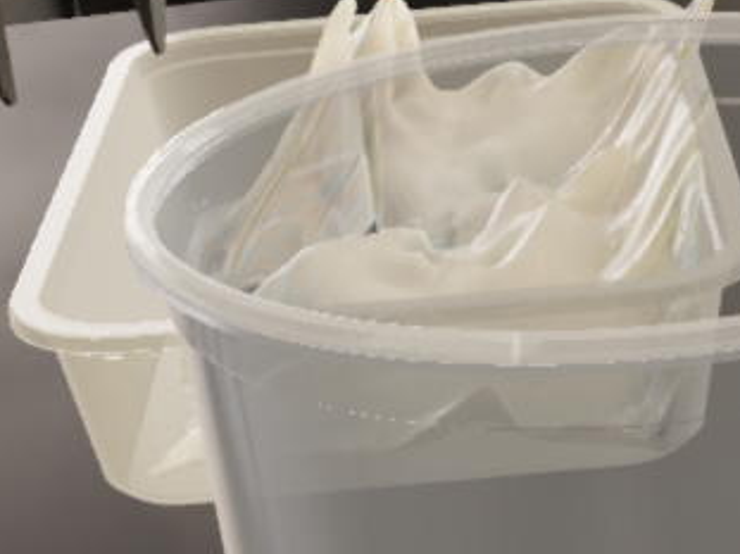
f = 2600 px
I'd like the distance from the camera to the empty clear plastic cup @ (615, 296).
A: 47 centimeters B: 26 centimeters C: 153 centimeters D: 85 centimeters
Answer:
B
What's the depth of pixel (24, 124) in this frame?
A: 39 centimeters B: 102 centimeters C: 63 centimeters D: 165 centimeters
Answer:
C
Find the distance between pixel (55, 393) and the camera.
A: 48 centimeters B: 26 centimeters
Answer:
A
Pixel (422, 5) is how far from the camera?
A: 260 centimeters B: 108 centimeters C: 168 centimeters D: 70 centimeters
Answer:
D
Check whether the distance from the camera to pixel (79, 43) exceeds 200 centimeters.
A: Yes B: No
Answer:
B
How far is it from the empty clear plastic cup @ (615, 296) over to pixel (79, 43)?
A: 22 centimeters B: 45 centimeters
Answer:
B
